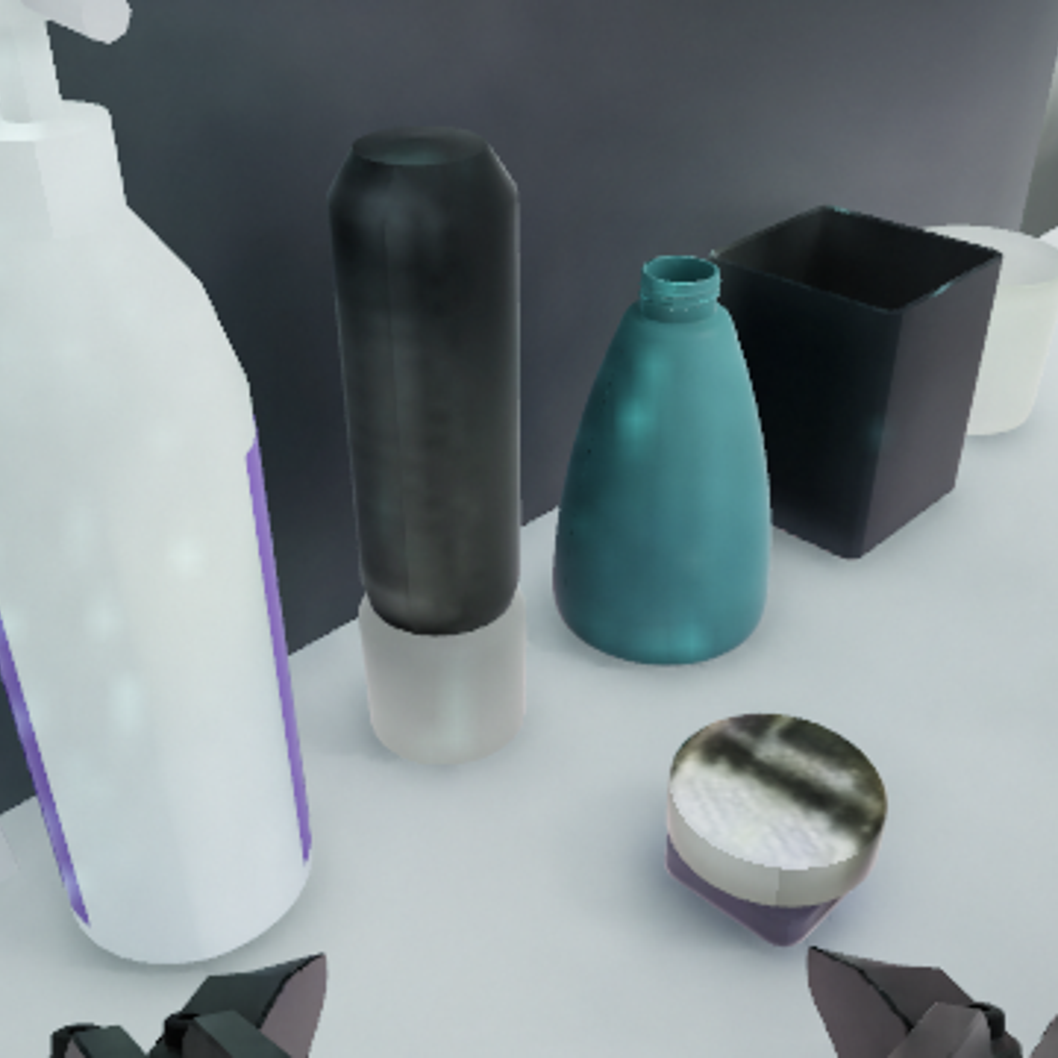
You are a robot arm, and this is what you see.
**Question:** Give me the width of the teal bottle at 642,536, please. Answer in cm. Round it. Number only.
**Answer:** 7

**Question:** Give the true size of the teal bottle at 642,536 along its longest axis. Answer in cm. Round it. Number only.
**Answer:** 14

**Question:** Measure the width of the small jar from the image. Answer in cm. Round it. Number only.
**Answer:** 6

